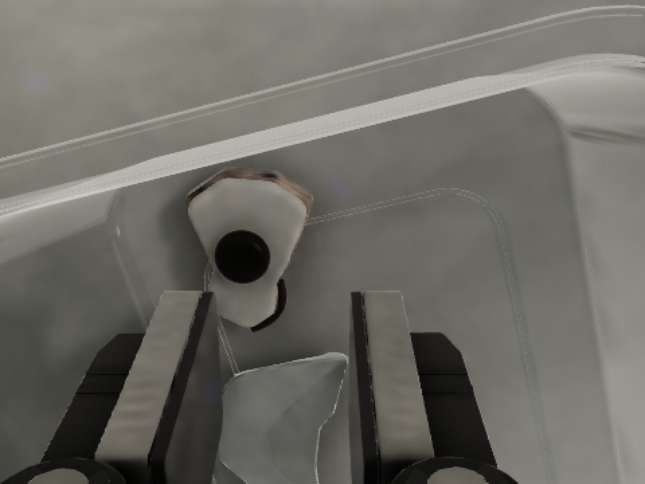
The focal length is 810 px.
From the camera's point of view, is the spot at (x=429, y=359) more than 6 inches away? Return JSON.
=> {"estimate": false}
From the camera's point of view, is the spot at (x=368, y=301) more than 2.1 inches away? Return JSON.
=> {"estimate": true}
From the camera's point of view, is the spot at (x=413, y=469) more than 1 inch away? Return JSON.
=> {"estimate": true}
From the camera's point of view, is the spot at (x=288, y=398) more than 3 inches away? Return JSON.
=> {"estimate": true}
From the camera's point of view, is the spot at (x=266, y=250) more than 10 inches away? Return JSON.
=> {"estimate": false}
